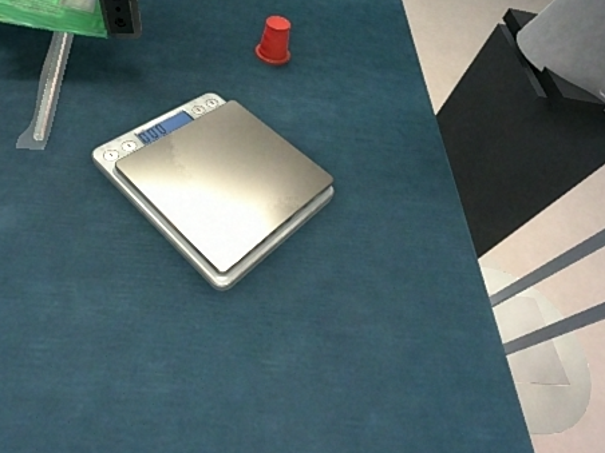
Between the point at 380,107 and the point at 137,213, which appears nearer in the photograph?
the point at 137,213

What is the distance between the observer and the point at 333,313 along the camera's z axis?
8.44 inches

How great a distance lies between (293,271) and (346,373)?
0.060 m

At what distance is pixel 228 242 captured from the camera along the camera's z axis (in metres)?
0.201

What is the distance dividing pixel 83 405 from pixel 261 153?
0.165 meters

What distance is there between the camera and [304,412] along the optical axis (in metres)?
0.184

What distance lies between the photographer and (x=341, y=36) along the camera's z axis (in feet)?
1.228

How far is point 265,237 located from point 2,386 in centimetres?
13.8

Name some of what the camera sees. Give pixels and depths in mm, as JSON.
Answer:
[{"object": "small red cup", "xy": [275, 30], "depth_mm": 303}, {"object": "digital kitchen scale", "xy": [186, 181], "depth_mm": 215}, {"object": "green packet", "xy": [78, 12], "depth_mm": 221}, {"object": "plastic wrapped straw", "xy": [46, 103], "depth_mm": 235}]

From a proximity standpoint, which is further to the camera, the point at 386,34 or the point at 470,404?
the point at 386,34

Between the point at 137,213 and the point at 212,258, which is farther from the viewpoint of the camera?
the point at 137,213

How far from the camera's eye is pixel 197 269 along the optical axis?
202 mm

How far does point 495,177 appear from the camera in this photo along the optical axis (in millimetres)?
499

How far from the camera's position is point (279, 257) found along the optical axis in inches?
8.83

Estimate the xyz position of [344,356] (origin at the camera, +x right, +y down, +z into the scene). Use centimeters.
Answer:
(2.1, 6.7, 20.3)

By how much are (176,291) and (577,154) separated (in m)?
0.481

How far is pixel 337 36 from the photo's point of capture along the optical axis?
37.3cm

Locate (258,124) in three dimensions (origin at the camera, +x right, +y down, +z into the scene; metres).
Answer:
(-0.031, -0.071, 0.254)
